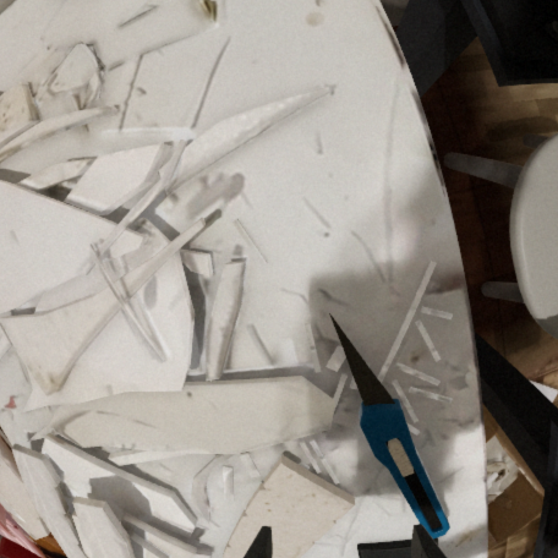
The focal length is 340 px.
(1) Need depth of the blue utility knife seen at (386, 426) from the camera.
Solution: Approx. 175 millimeters.
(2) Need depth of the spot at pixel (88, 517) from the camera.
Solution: Approx. 191 millimeters.
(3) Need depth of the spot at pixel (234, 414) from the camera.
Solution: Approx. 189 millimeters.
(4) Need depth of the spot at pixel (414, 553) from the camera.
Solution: Approx. 83 millimeters.
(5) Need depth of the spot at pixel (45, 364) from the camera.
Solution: Approx. 197 millimeters.
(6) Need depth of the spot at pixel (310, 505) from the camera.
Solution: Approx. 201 millimeters.
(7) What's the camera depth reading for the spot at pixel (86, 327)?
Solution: Approx. 184 millimeters.
